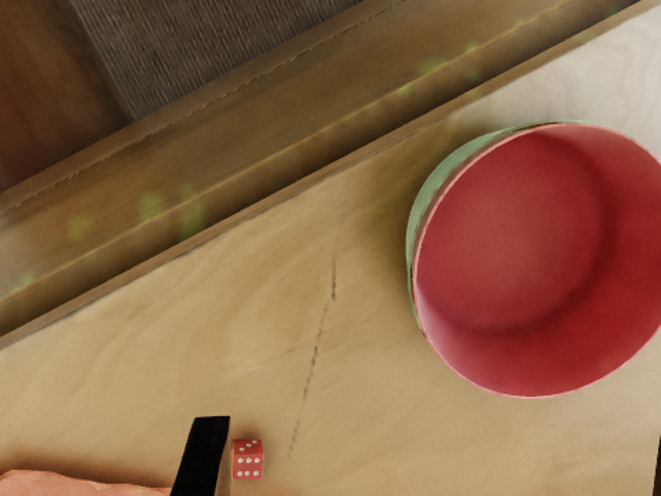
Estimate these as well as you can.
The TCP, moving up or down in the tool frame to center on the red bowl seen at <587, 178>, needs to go 2.8 cm up.
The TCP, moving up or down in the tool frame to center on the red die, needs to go 10.8 cm down.
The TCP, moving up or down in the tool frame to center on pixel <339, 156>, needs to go 3.3 cm up.
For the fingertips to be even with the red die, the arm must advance 18.5 cm.
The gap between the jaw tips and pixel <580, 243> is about 22.6 cm.
